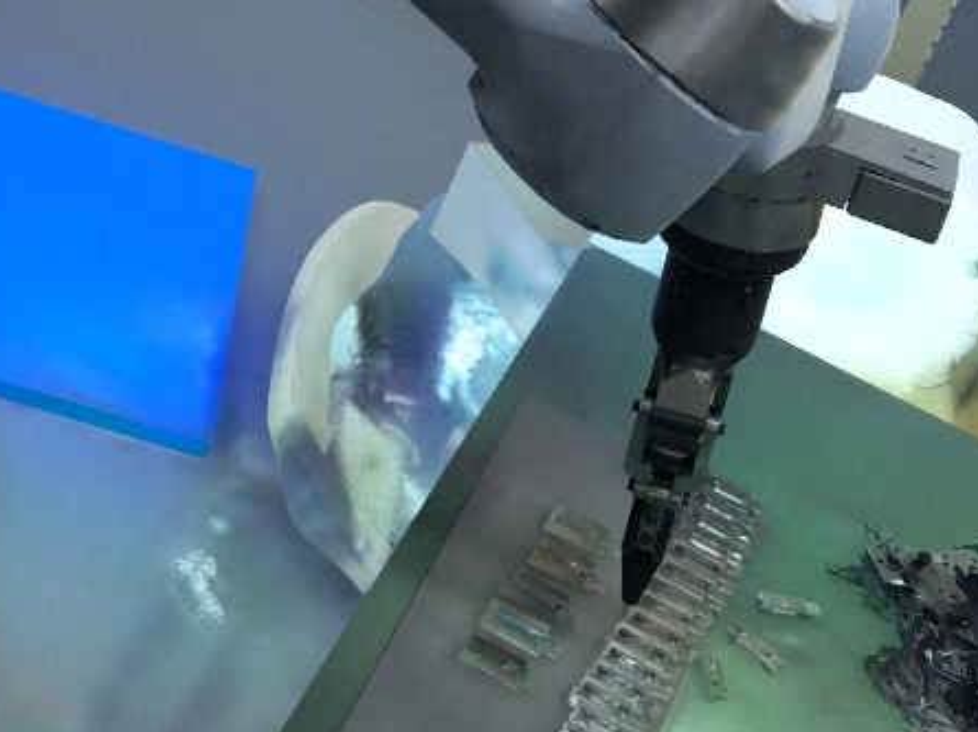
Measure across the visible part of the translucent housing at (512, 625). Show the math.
Real span ≈ 3.9 cm
Endpoints: (485, 612), (560, 649)
Apparent span = √((560 − 485)² + (649 − 612)²) = 84 px
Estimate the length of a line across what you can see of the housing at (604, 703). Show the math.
Real span ≈ 3.6 cm
Endpoints: (574, 688), (645, 724)
Apparent span = √((645 − 574)² + (724 − 688)²) = 80 px
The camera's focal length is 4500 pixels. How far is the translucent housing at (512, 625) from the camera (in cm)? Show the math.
Depth = focal length × real span / apparent span = 4500 × 3.9 / 84 = 208.9 cm
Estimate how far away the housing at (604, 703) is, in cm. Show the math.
Depth = focal length × real span / apparent span = 4500 × 3.6 / 80 = 202.5 cm
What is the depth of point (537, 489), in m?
2.194
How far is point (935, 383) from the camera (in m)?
3.400
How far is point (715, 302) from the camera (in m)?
1.979
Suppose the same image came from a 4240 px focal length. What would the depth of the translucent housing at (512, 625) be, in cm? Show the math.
Depth = focal length × real span / apparent span = 4240 × 3.9 / 84 = 196.9 cm
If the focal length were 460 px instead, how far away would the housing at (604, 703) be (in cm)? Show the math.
Depth = focal length × real span / apparent span = 460 × 3.6 / 80 = 20.7 cm
